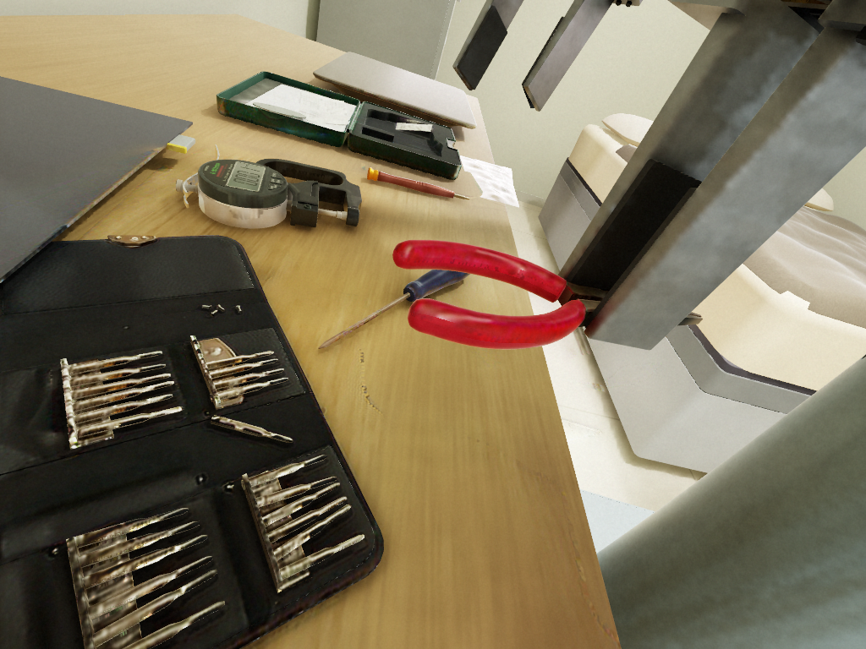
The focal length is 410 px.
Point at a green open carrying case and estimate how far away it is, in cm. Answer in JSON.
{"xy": [431, 149], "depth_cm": 52.3}
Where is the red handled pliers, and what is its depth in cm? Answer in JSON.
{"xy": [534, 326], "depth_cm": 11.6}
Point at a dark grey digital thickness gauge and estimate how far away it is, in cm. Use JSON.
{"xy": [268, 190], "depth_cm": 26.9}
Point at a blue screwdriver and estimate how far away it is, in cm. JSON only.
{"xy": [431, 280], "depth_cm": 26.5}
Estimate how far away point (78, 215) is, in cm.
20.4
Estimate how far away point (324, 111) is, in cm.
49.6
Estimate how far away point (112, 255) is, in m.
0.20
